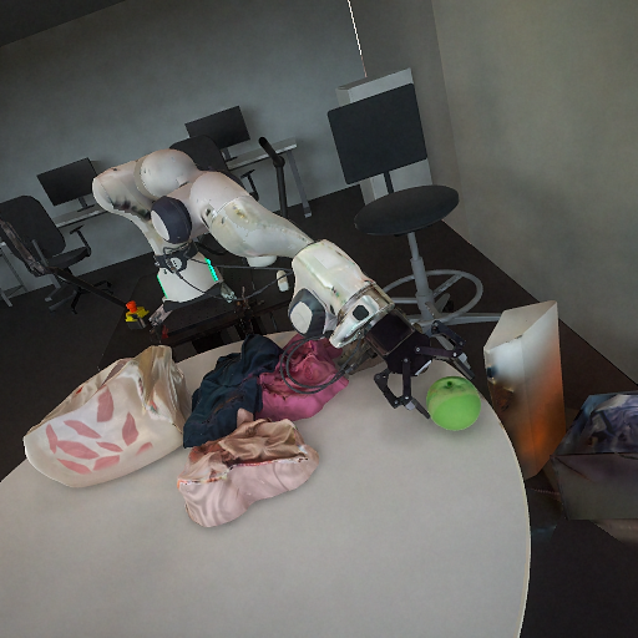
closer to viewer the spot at (371, 385) vs the green apple near (450, 394): The green apple near (450, 394)
the stop button near (132, 319) depth: 1381 mm
real distance the spot at (399, 163) to the dark blue cloth near (218, 409): 1591 mm
less depth (the spot at (459, 583) vs the bag near (85, 441)): The spot at (459, 583)
the dark blue cloth near (218, 409)-the spot at (561, 104) closer to camera: The dark blue cloth near (218, 409)
the spot at (72, 548) vs the spot at (399, 163) nearer camera: The spot at (72, 548)
